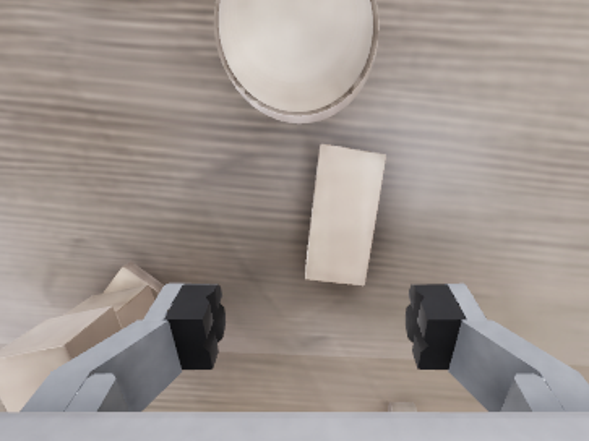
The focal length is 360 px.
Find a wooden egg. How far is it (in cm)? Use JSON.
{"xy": [283, 57], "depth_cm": 8.6}
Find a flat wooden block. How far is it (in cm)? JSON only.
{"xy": [343, 193], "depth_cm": 15.7}
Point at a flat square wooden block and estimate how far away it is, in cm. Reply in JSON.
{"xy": [128, 281], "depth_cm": 17.6}
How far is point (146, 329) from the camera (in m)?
0.08
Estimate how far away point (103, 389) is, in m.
0.07
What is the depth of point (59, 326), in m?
0.14
